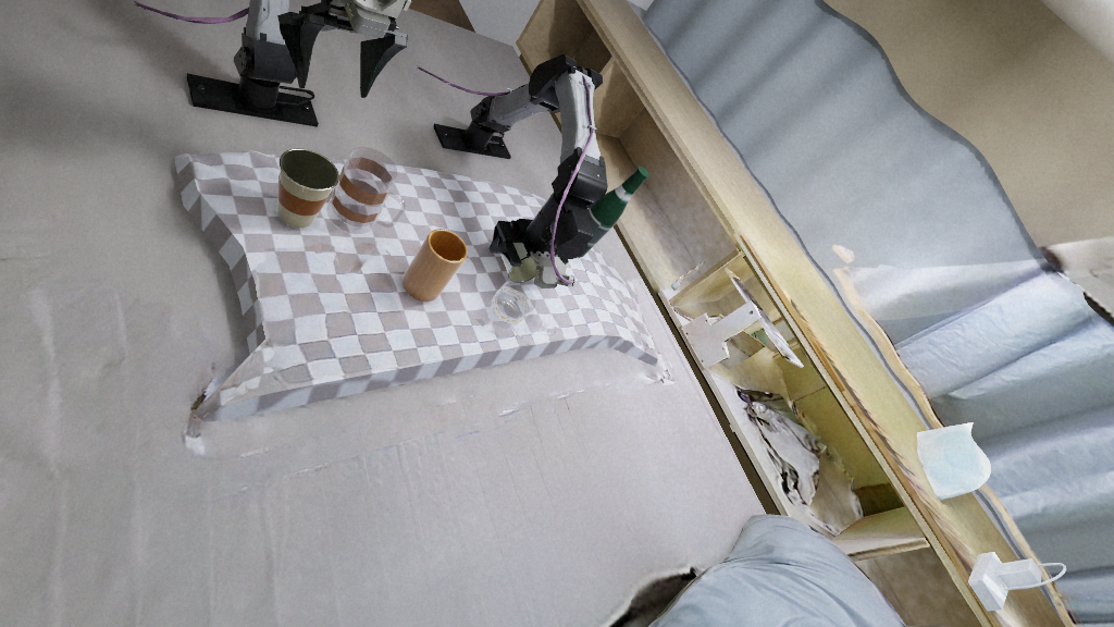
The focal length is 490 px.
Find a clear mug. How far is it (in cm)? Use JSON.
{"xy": [366, 186], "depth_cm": 78.1}
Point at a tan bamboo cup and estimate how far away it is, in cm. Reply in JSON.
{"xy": [437, 249], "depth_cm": 85.8}
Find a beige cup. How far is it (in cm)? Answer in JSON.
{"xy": [304, 203], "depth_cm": 75.2}
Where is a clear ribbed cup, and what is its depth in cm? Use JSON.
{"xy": [512, 306], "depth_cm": 96.8}
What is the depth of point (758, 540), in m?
1.021
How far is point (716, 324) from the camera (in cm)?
125.6
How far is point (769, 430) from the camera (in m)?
1.248
